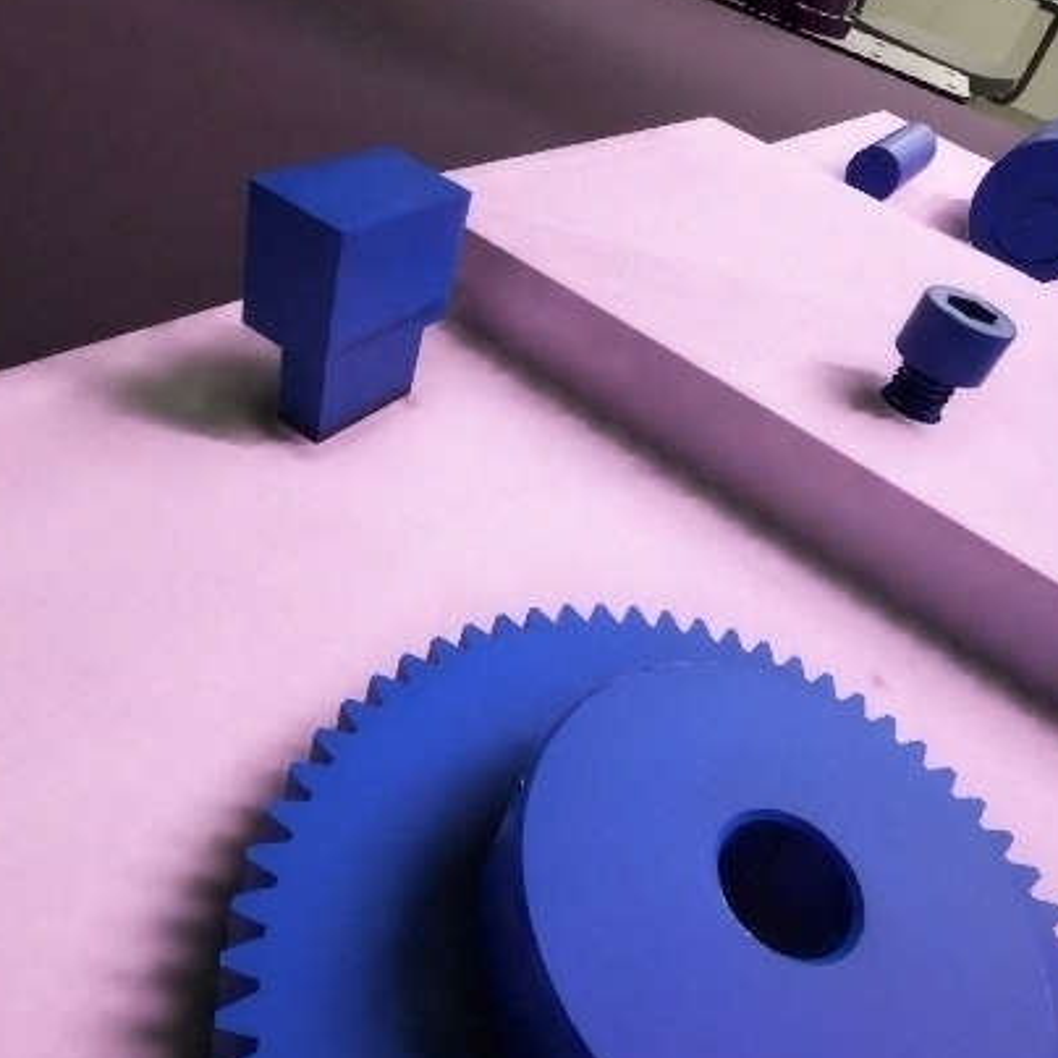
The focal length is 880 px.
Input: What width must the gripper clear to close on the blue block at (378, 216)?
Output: 2.3 cm
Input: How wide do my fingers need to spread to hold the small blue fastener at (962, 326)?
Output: 1.2 cm
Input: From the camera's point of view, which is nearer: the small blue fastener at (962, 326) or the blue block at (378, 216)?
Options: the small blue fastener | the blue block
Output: the blue block
